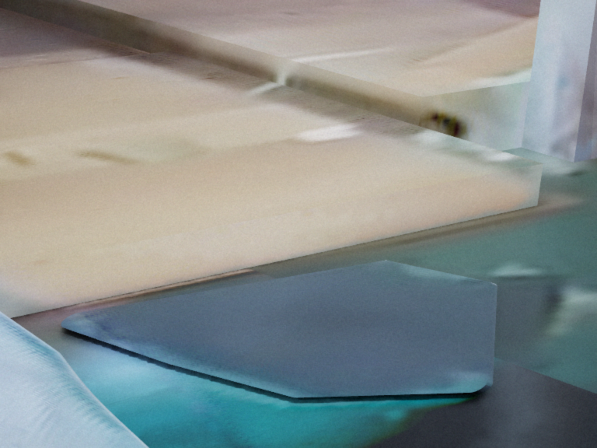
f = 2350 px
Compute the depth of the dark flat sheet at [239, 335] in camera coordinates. approx. 1.04 meters
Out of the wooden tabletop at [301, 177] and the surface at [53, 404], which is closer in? the surface at [53, 404]
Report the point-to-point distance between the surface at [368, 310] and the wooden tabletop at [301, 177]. approx. 0.15 meters
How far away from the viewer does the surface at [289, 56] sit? approx. 1.46 meters
